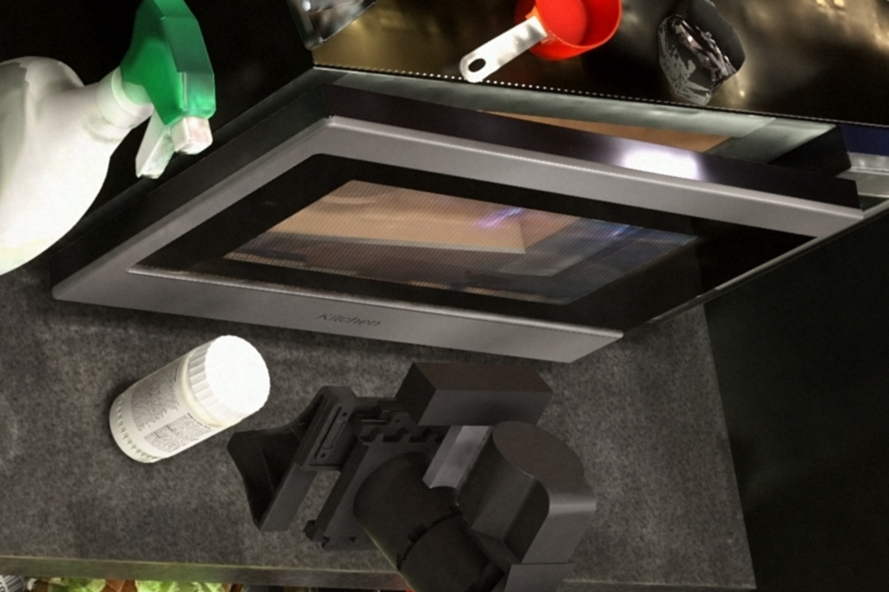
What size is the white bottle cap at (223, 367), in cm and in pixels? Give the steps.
True size ≈ 5.1 cm
Edges: (209, 341), (249, 414)
Size in the image = √((249 - 209)² + (414 - 341)²) = 83 px
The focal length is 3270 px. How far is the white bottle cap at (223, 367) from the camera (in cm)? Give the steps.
Depth = focal length · true size / size in the image = 3270 · 5.1 / 83 = 200.9 cm
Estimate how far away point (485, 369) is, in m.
1.85
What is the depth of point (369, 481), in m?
1.87
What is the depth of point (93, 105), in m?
1.89
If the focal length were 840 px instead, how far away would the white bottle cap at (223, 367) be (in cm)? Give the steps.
Depth = focal length · true size / size in the image = 840 · 5.1 / 83 = 51.6 cm
